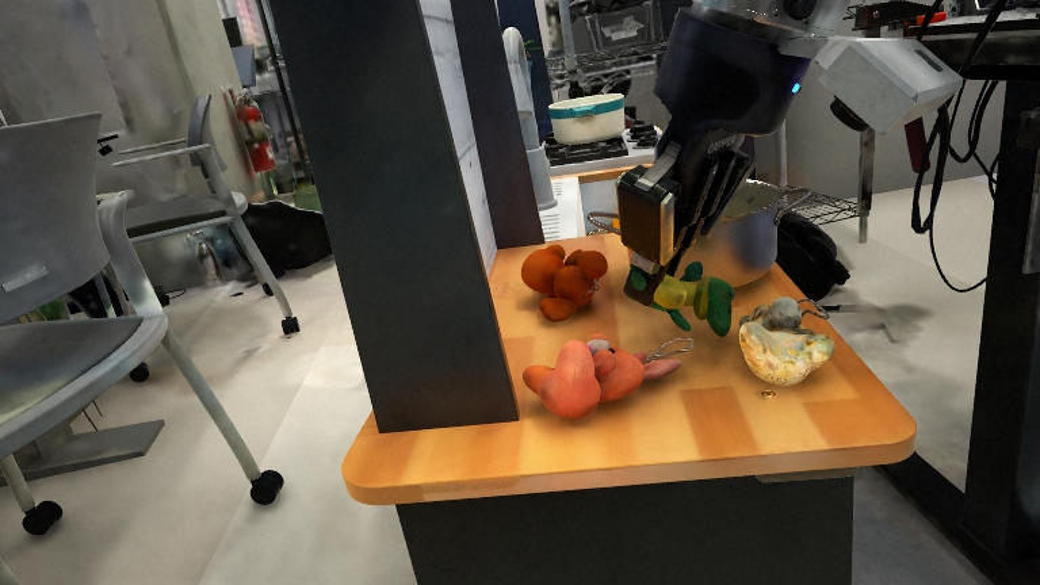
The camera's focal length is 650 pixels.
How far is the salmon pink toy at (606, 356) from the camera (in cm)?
36.7
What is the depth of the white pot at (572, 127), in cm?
103.8
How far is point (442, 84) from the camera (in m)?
0.521
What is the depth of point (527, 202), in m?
0.676
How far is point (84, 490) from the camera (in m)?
1.477
